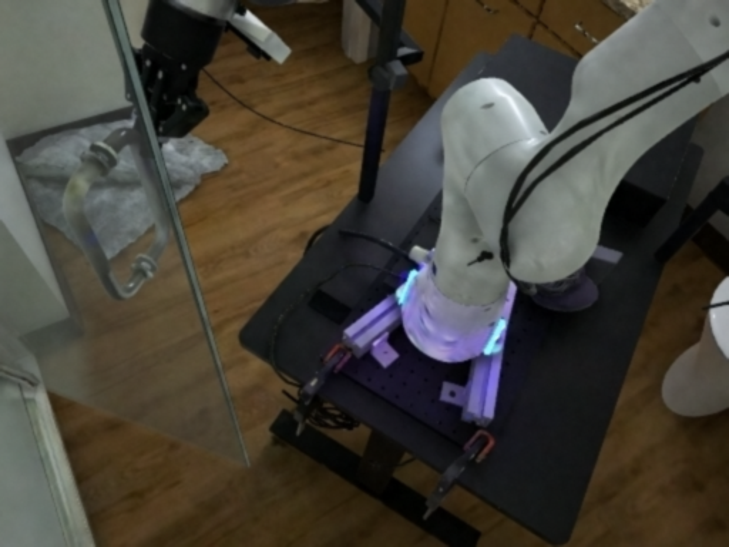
Report the depth difference of the flat oval disc seen at 577,298 with respect to the clamp seen at 446,476.
Answer: approx. 17.4 centimetres
Of the loose cord seen at 353,234 and the spot at pixel 362,131, which lies nearer to the camera?
Answer: the loose cord seen at 353,234
So how far away from us is the spot at pixel 513,517 in this picture?
Answer: approx. 81.0 centimetres
From the camera, how far is the spot at pixel 651,351?
Answer: approx. 184.6 centimetres
does the camera sit more than 310 centimetres from the spot at pixel 194,465
Write 1 for yes and 0 for no.
Answer: 0
